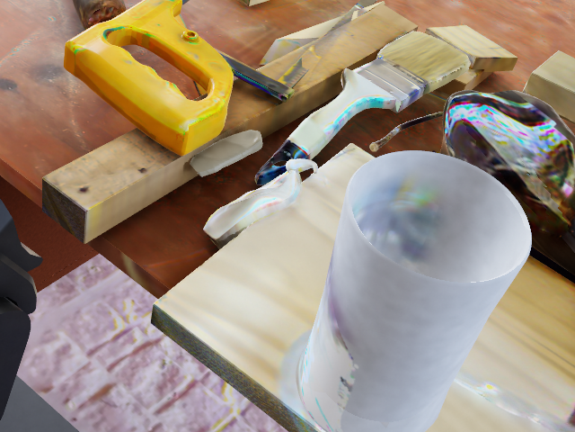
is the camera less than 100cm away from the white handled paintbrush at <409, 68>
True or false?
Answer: True.
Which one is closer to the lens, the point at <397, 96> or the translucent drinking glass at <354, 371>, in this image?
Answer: The translucent drinking glass at <354, 371> is closer.
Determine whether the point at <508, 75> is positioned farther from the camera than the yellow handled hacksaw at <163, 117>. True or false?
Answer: True.
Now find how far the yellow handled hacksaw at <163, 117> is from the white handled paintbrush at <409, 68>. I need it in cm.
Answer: My estimate is 22.0cm.
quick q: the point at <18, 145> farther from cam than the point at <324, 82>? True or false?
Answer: False.
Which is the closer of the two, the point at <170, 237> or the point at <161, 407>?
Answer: Closer: the point at <170, 237>
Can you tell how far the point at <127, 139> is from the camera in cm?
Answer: The point at <127, 139> sits about 49.2cm away.
